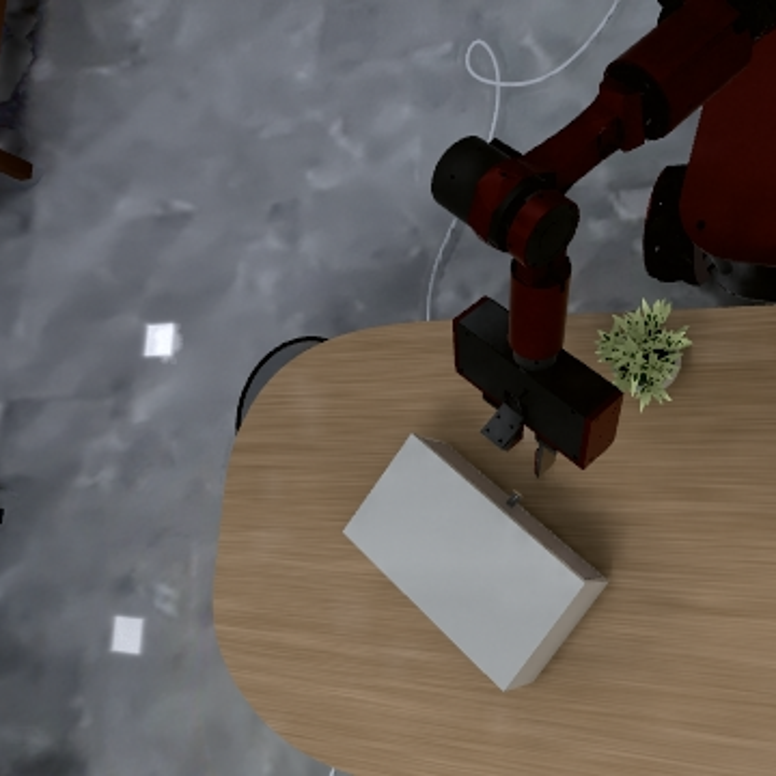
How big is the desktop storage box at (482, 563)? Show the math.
True size ≈ 25.7 cm
Edges: (386, 467), (562, 643)
Apparent size = sqrt((562 - 386)^2 + (643 - 467)^2) = 249 px
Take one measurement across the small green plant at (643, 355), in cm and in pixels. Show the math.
True size ≈ 8.6 cm
Edges: (614, 374), (687, 328)
Apparent size = sqrt((687 - 614)^2 + (374 - 328)^2) = 86 px
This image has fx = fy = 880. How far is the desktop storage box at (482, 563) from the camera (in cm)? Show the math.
Depth = focal length * true size / apparent size = 880 * 25.7 / 249 = 90.8 cm
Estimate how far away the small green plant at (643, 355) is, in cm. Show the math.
Depth = focal length * true size / apparent size = 880 * 8.6 / 86 = 88.0 cm
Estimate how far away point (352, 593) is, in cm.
103.6
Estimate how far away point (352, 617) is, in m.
1.030
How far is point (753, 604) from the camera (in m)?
0.840
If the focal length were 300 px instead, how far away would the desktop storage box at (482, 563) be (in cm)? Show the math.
Depth = focal length * true size / apparent size = 300 * 25.7 / 249 = 31.0 cm
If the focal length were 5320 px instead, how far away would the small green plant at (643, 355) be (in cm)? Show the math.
Depth = focal length * true size / apparent size = 5320 * 8.6 / 86 = 532.0 cm
